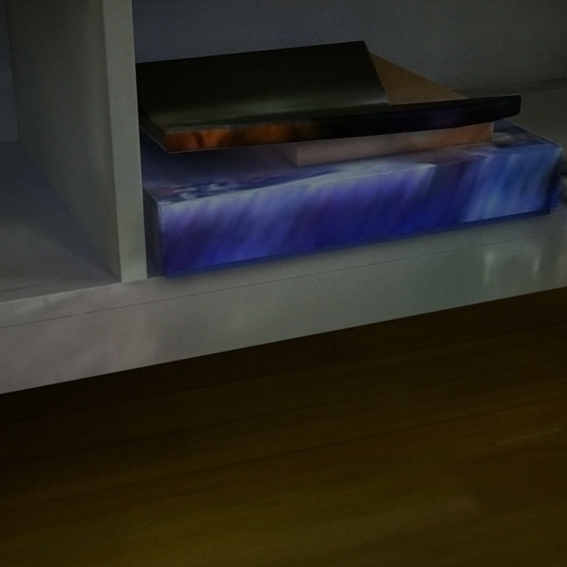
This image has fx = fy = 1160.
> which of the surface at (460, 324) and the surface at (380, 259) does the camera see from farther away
surface at (460, 324)
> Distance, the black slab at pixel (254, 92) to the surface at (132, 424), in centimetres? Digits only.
27
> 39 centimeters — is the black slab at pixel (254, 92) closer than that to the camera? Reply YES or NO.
NO
